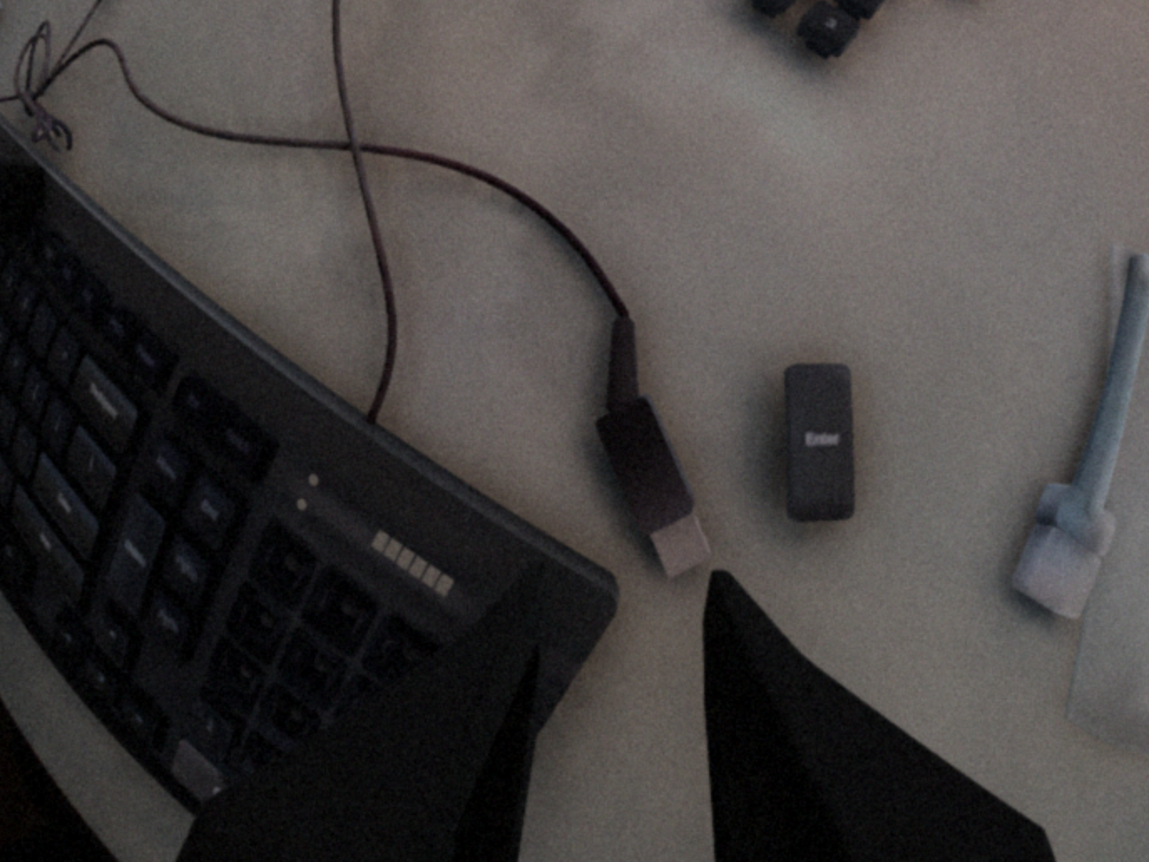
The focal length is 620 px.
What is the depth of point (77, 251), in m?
0.144
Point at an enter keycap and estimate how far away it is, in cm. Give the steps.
Pixel: (823, 415)
Endpoints: (818, 363), (820, 520)
Apparent span = √((820 - 818)² + (520 - 363)²) = 157 px
Physical span ≈ 3.7 cm
Depth = focal length × physical span / apparent span = 620 × 3.7 / 157 = 14.6 cm
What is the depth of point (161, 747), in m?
0.128
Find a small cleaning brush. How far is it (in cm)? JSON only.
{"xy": [1041, 573], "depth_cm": 13.7}
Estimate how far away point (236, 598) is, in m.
0.132
